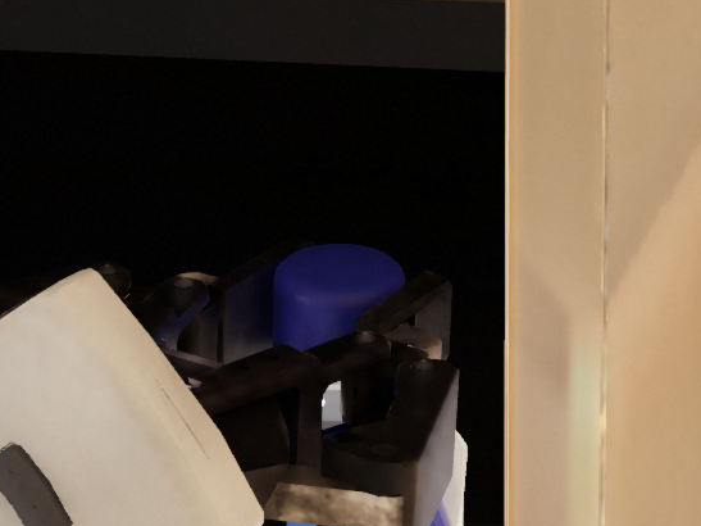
Question: Which of point <579, 322> or point <12, 286> is the shorter distance from the camera? Tell me briefly.
Answer: Closer: point <579, 322>

Question: Estimate how far from the lens point <526, 177> is. Tell me briefly.
Answer: About 74.9 centimetres from the camera.

Question: Are the camera and point <259, 362> less than 160 centimetres apart? Return a boolean.
Answer: true

Question: is point <27, 323> further away than 70 centimetres from cam
Return a boolean.
Answer: true

Question: What's the depth of point <647, 456> in this frame? Tell me briefly.
Answer: Roughly 77.8 centimetres from the viewpoint.

Question: Report the depth value at point <588, 372>. Tell me briefly.
Answer: 75.7 centimetres.

Question: distance from point <647, 456> to point <27, 323>? Tell me briefly.
Answer: Straight line: 26.0 centimetres.

Question: Estimate, in the real 3D scene, the distance from point <12, 286> to point <526, 177>. Answer in a sentence.
Answer: I'd say 44.7 centimetres.

